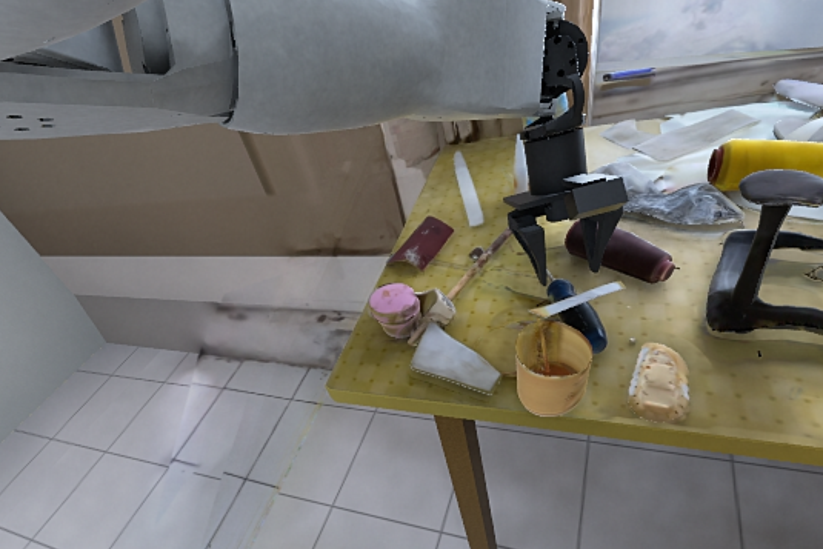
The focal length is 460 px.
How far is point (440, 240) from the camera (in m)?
0.730
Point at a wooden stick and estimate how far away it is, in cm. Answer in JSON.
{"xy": [485, 256], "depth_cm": 66.5}
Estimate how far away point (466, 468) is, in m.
0.754
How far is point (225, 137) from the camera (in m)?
1.240
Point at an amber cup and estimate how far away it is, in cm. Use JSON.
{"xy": [565, 354], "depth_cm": 48.1}
